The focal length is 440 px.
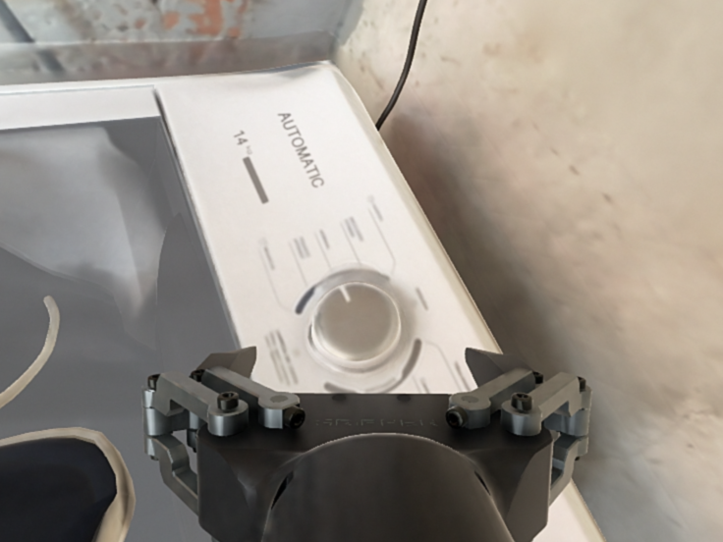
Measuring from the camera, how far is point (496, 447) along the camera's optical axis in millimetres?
109

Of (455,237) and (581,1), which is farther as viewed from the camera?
(455,237)

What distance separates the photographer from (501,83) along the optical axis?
0.447 metres

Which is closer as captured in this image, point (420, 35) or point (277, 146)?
point (277, 146)

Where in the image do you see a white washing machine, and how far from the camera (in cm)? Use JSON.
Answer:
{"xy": [254, 175], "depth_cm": 36.4}

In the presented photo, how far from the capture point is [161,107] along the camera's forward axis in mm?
383

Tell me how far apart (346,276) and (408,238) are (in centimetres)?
5.7

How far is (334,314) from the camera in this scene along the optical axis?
0.971 feet

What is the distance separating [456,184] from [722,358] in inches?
11.80

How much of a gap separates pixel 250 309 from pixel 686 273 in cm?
32.7

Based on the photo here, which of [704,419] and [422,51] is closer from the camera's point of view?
[704,419]

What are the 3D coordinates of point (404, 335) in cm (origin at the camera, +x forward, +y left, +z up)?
(31.1, -3.0, -4.5)

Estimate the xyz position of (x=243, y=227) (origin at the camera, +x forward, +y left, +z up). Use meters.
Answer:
(0.342, 0.092, 0.034)

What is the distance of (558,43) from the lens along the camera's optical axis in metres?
0.390

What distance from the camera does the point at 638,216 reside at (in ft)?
1.182

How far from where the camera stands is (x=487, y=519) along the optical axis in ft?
0.235

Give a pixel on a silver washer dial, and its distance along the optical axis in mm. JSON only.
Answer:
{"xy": [353, 314], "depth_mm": 296}

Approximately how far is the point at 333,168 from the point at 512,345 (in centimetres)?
28.5

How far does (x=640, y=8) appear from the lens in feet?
1.089
